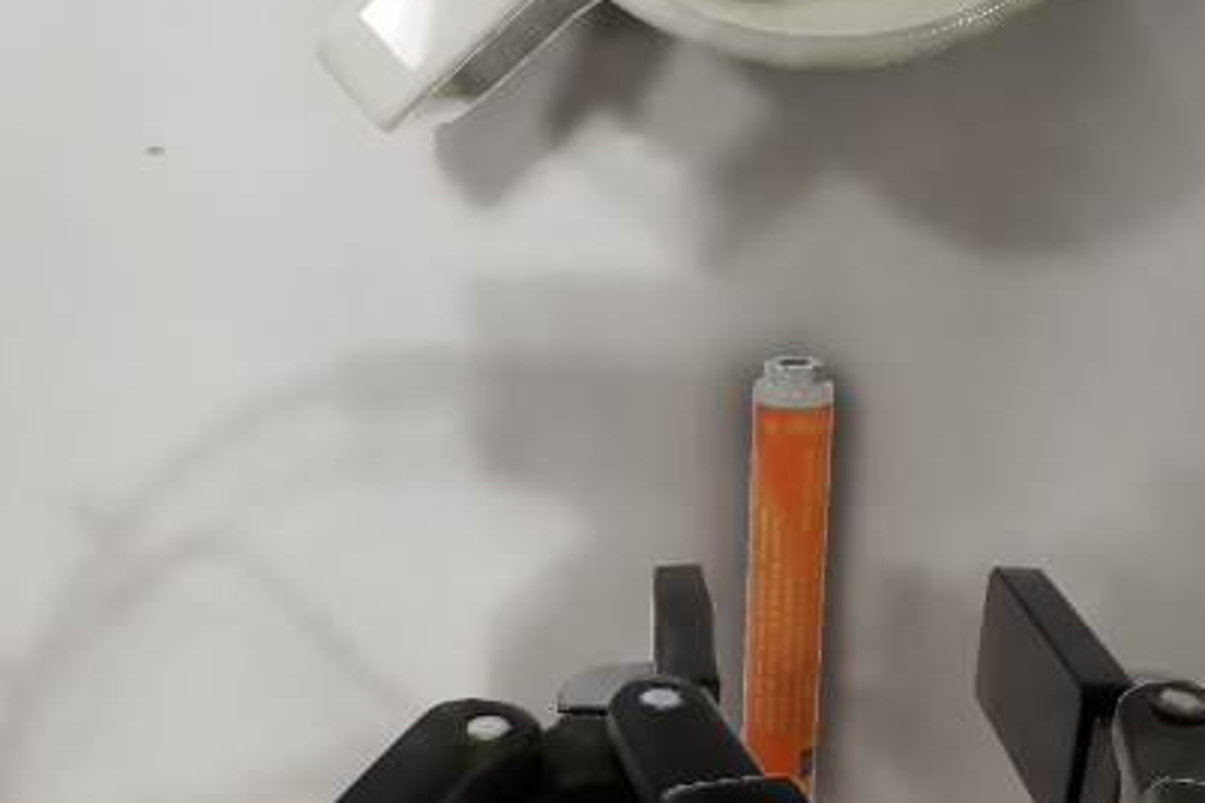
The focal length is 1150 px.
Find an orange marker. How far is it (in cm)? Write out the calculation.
Position in the image: (774, 543)
Edges: (749, 576), (824, 578)
Size in pixels = sqrt((824 - 749)^2 + (578 - 576)^2) = 75 px
Physical size ≈ 1.5 cm
Depth = focal length * physical size / size in pixels = 1150 * 1.5 / 75 = 23.0 cm
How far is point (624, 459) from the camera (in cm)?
24.5
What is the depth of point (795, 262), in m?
0.23
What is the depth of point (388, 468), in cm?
24.5
